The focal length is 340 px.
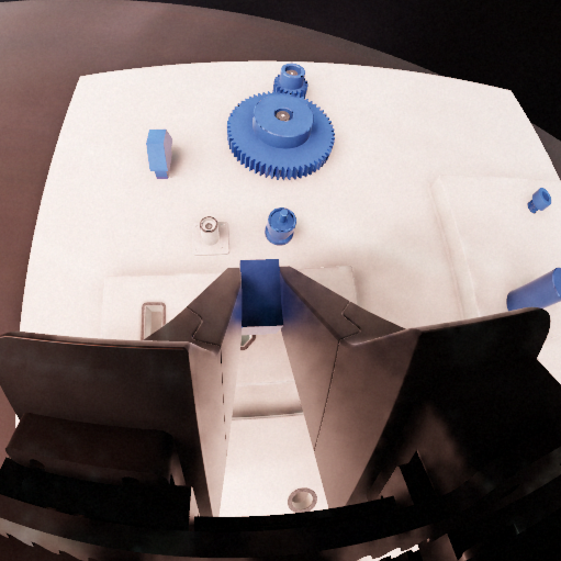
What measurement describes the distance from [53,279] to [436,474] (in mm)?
177

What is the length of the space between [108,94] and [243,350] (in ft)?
0.62

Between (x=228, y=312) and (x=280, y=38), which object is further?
(x=280, y=38)

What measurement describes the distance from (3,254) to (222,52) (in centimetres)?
21.3

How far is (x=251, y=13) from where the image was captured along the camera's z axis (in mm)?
612

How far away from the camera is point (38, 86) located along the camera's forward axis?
0.19m

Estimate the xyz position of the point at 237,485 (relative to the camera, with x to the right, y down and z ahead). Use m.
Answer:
(-0.015, 0.087, 0.126)

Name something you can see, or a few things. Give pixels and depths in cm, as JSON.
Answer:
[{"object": "small blue gear", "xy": [302, 86], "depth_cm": 19.2}, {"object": "blue rectangular block", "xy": [256, 311], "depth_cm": 10.0}, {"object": "small blue block", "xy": [163, 145], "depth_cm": 15.1}, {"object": "small blue stepped cylinder", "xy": [285, 221], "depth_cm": 15.8}, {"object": "short blue cylinder", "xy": [553, 290], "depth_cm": 12.7}]

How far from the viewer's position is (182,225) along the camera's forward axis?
0.17 m

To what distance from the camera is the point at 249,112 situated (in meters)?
0.18

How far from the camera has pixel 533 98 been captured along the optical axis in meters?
0.57

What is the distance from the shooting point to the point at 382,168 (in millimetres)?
192

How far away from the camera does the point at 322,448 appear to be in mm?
74

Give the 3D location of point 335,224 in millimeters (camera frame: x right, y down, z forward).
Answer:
(29, -29, 177)

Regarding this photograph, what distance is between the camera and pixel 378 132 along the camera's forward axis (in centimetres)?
20.1

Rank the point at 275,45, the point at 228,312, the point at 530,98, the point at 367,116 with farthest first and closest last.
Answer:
the point at 530,98
the point at 275,45
the point at 367,116
the point at 228,312

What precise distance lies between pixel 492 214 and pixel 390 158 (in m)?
0.07

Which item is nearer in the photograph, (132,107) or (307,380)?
(307,380)
